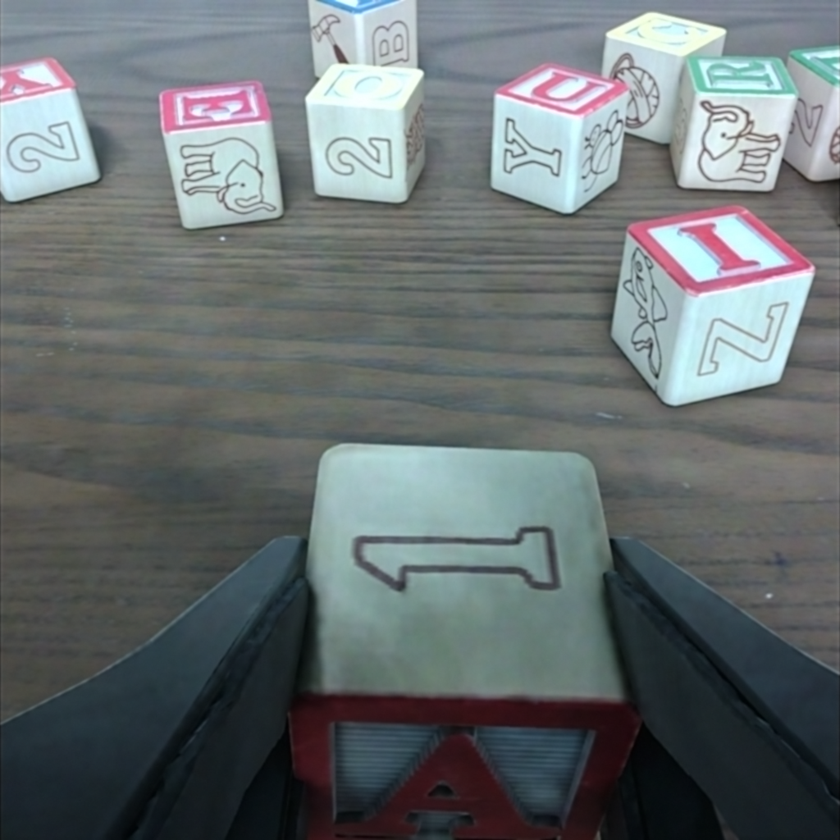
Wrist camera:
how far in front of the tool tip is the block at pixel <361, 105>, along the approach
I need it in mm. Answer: Approximately 192 millimetres.
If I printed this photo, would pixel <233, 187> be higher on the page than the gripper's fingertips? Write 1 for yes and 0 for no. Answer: 1.
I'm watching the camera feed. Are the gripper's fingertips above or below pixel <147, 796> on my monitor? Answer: Above.
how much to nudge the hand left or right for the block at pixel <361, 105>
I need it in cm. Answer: 2.0 centimetres to the left.
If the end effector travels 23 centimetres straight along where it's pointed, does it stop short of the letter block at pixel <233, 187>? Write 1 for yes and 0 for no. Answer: 0
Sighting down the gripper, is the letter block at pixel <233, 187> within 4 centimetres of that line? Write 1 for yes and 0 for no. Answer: 0
